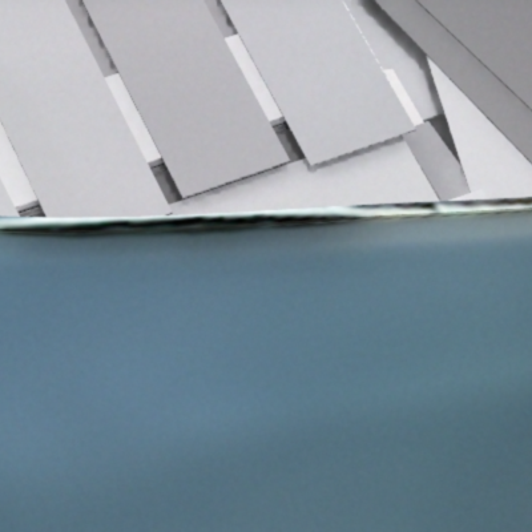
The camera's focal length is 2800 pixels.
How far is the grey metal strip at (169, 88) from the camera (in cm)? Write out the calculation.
True size ≈ 3.7 cm
Opposite edges: (135, 106), (233, 56)
Apparent size = sqrt((233 - 135)^2 + (106 - 56)^2) = 110 px
Distance = focal length * true size / apparent size = 2800 * 3.7 / 110 = 94.2 cm
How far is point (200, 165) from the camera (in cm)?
86.4
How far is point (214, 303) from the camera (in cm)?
68.8
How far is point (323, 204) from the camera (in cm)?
86.4
